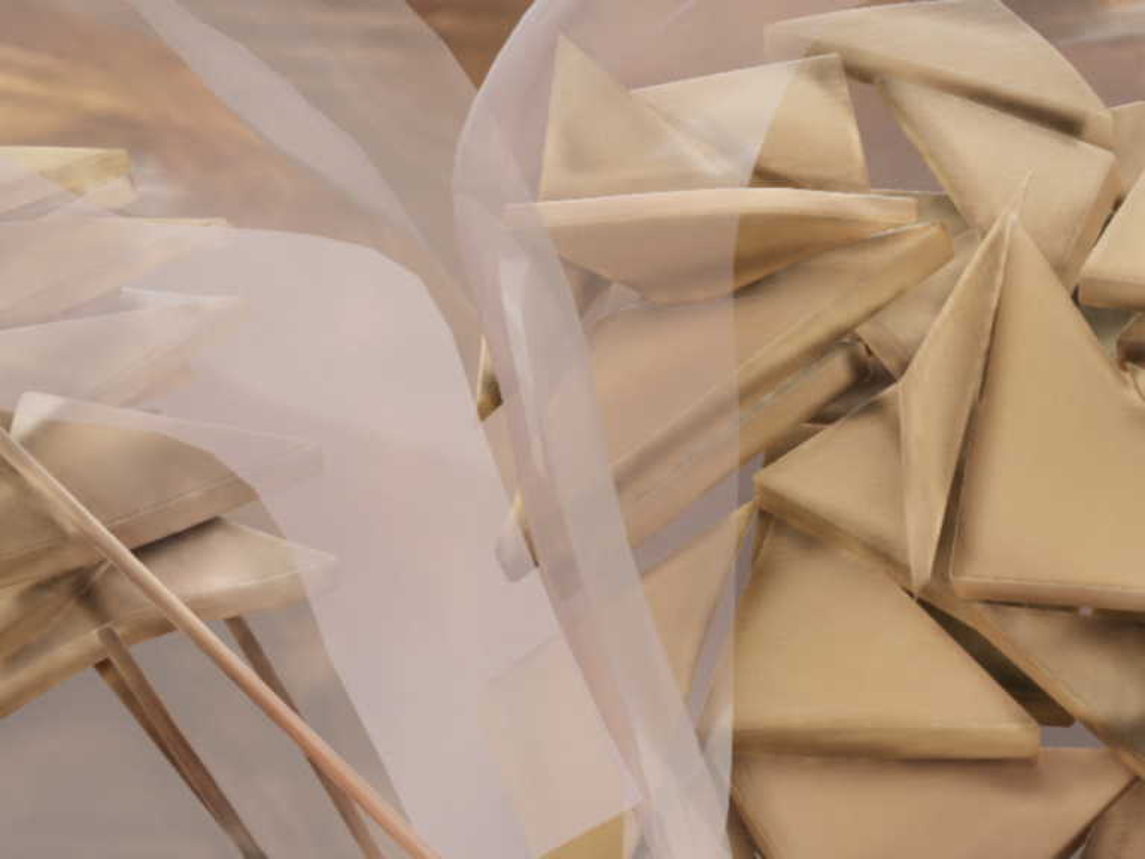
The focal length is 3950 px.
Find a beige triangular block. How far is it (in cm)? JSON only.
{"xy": [1036, 436], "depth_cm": 49.8}
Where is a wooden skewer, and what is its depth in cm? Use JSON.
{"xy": [115, 554], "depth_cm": 49.0}
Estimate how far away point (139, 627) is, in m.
0.53
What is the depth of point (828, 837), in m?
0.50
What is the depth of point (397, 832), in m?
0.45
